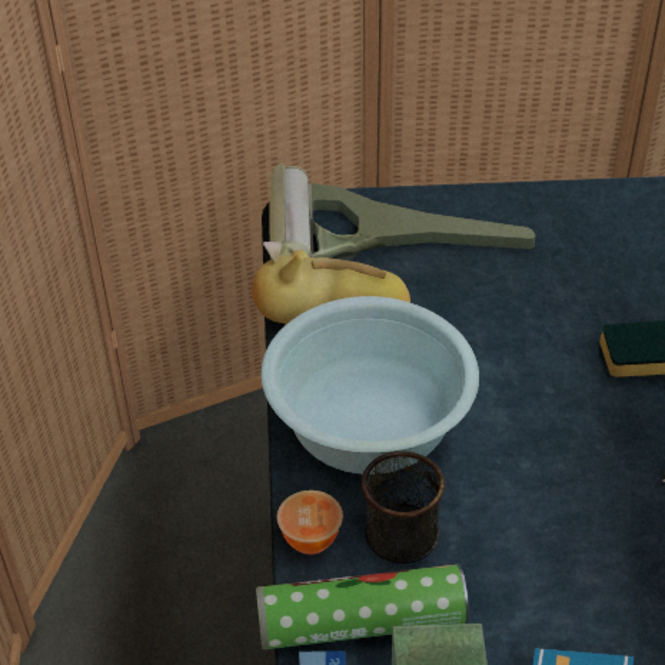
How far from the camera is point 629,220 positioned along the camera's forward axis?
1.935m

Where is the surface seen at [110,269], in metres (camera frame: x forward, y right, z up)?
(2.288, -0.397, 0.112)

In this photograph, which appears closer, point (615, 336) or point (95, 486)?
point (615, 336)

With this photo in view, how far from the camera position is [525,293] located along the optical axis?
1820mm

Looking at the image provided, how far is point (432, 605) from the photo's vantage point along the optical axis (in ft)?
4.506

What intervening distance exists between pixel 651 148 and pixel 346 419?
43.20 inches

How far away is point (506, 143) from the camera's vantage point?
2.401m

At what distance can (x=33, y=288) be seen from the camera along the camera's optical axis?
2044 mm

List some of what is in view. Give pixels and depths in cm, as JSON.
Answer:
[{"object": "light blue basin", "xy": [348, 399], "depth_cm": 167.2}, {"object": "light green lint roller", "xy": [389, 230], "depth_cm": 189.0}, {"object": "mesh pen holder", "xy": [392, 535], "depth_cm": 145.1}, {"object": "green chips can", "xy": [383, 608], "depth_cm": 136.9}]

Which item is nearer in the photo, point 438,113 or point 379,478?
point 379,478

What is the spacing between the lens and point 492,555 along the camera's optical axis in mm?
1491

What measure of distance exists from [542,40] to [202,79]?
2.002 feet

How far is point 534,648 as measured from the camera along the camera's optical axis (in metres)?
1.399

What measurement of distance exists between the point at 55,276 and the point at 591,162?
103.9cm

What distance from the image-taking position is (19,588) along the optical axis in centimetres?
218.1

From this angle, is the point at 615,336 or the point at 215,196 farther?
the point at 215,196

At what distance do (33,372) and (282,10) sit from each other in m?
0.721

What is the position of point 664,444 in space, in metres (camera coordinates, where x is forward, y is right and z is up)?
(1.612, 0.427, -0.143)
